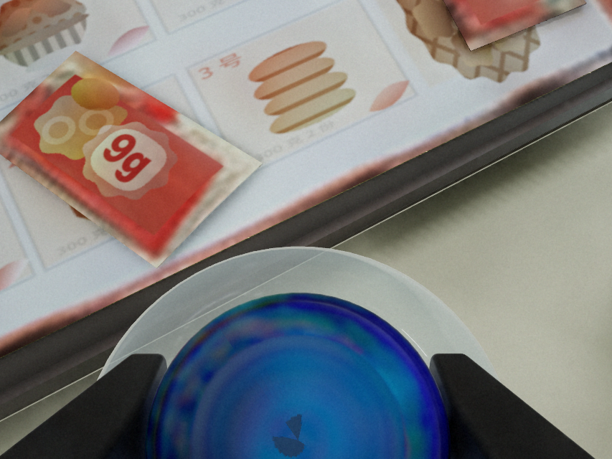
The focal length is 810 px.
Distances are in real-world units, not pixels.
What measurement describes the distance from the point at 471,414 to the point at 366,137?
9.90 inches

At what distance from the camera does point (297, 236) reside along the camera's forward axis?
31.6 cm

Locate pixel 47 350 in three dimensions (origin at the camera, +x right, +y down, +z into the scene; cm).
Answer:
(-9.6, 4.5, 30.3)

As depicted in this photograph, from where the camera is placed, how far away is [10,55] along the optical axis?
13.23 inches

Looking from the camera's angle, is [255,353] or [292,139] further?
[292,139]

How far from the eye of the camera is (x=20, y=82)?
1.091 feet

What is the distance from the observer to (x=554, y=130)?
1.026ft

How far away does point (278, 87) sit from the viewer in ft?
1.091

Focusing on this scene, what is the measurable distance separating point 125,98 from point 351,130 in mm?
91

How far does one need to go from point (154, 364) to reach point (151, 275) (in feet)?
0.721

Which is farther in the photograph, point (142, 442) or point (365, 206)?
point (365, 206)

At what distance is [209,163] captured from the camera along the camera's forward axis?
0.316 meters

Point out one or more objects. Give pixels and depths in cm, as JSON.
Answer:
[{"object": "small red packet", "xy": [130, 161], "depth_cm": 31.3}]

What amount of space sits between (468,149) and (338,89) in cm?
5.8

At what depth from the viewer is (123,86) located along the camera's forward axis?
32.7 centimetres

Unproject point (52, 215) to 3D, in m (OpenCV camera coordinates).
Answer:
(-0.099, -0.005, 0.316)

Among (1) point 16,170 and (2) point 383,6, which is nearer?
(1) point 16,170

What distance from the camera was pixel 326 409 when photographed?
8.3cm
